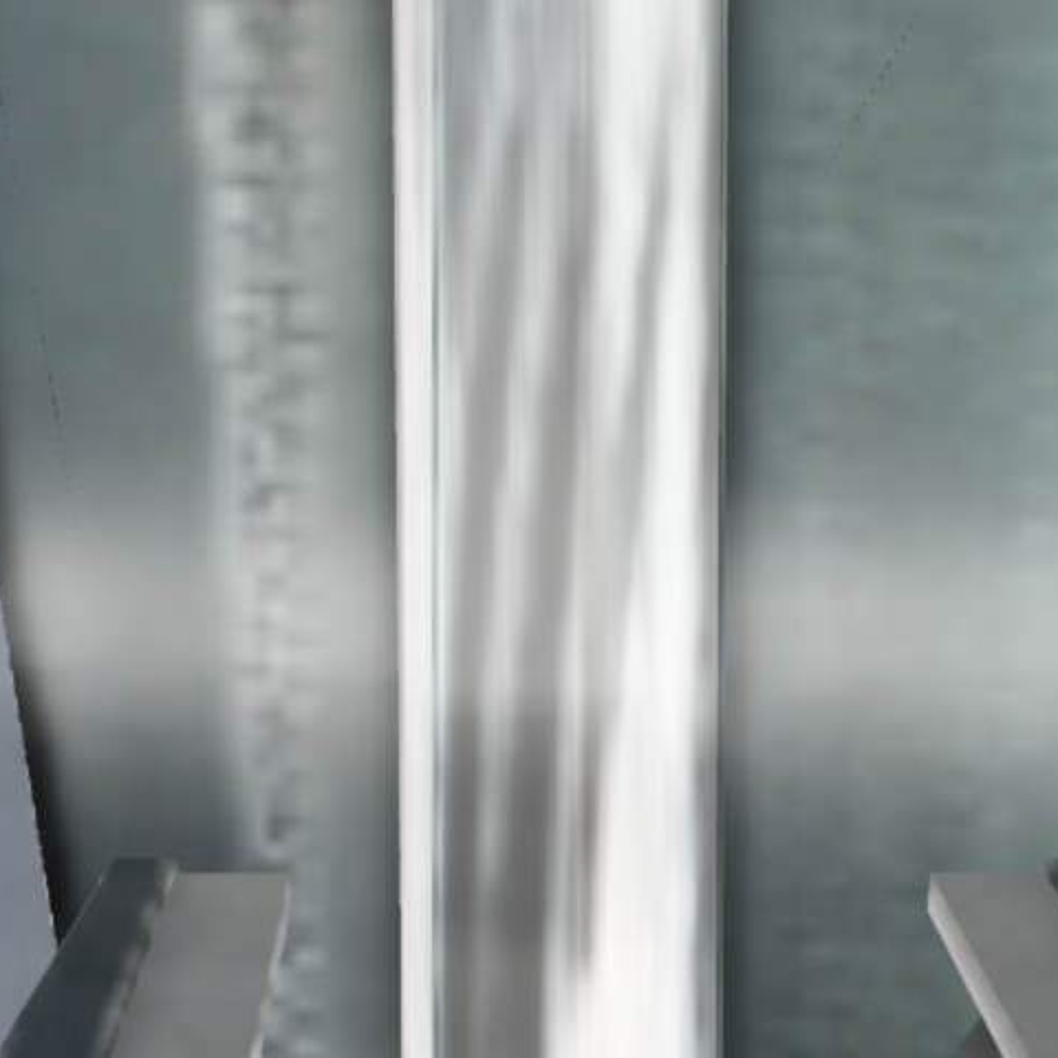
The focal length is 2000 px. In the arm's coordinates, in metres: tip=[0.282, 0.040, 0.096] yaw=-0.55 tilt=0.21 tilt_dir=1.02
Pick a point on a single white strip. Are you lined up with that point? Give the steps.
Single white strip: pixel (578, 223)
Where the gripper would land: (571, 852)
Gap right in the picture ≈ 0.001 m
Gap up in the picture ≈ 0.057 m
Picture right, in the arm's axes = (cos(yaw), sin(yaw)) = (cos(-0.55), sin(-0.55)) = (0.853, -0.523)
Picture up, in the arm's axes = (-sin(yaw), cos(yaw)) = (0.523, 0.853)
Move = gap right × picture right + gap up × picture up = 0.001 × (0.853, -0.523) + 0.057 × (0.523, 0.853) = (0.031, 0.048) m
Target = tip + move = (0.282, 0.040) + (0.031, 0.048) = (0.313, 0.088) m
Distance to move = √(0.031² + 0.048²) = 0.057 m
Lined up (within 0.02 m)? 0.057 ≥ 0.02, so no
